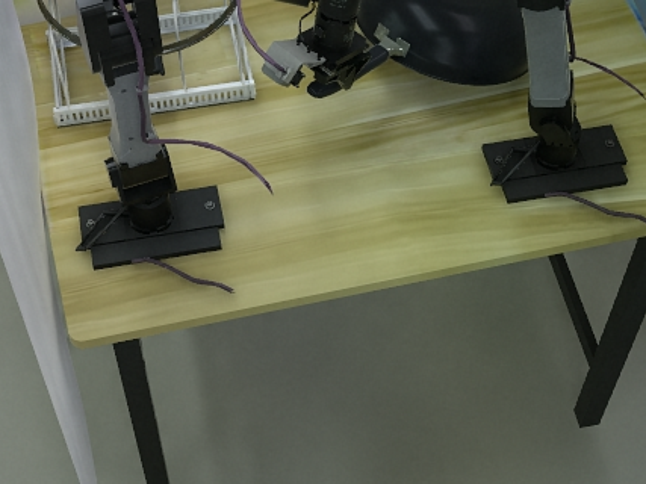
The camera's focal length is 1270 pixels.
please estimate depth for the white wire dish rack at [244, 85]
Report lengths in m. 1.99
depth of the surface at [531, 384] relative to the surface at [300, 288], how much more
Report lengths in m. 0.75
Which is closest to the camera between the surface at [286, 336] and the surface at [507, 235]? surface at [507, 235]
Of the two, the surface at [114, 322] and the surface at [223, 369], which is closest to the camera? surface at [114, 322]
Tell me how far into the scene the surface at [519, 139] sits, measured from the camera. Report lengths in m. 1.96
